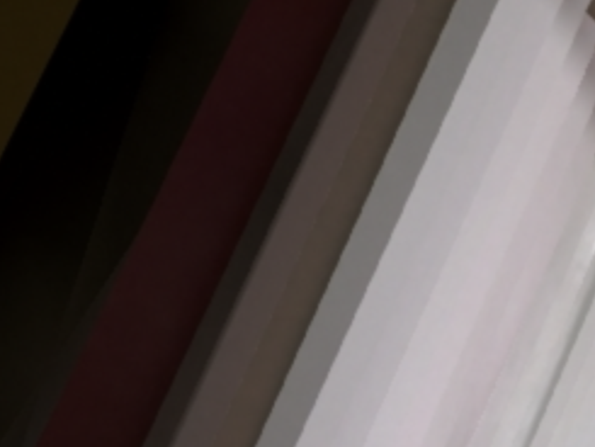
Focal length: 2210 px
camera to point [173, 132] longer than camera to point [482, 389]? Reply YES or NO. -> NO
does point [540, 348] exceed 300 centimetres in distance from the camera
Reply YES or NO. -> NO
Distance of point [278, 343] relative to point [144, 10] in cm? -> About 19.4 centimetres apart.
If I'm looking through this camera, how far away is point [278, 343] in cm? -> It's roughly 119.8 centimetres from the lens.
